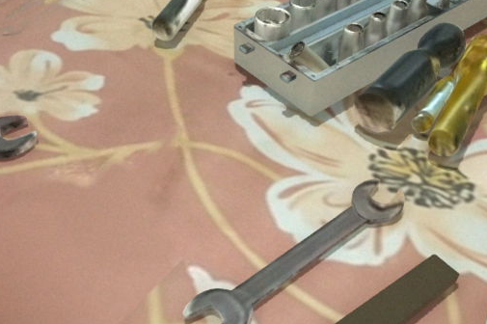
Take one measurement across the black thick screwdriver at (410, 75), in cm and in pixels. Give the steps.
Real span ≈ 2.1 cm
Endpoints: (395, 61), (427, 92)
Span in the image = sqrt((427 - 395)^2 + (92 - 61)^2) = 45 px
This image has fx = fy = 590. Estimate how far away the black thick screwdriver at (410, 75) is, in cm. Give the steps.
Distance = focal length * real span / span in the image = 590 * 2.1 / 45 = 27.5 cm
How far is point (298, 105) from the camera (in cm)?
28.9
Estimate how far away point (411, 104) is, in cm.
27.5
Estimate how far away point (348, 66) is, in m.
0.28
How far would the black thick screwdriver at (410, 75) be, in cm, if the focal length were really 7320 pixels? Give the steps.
Distance = focal length * real span / span in the image = 7320 * 2.1 / 45 = 341.6 cm
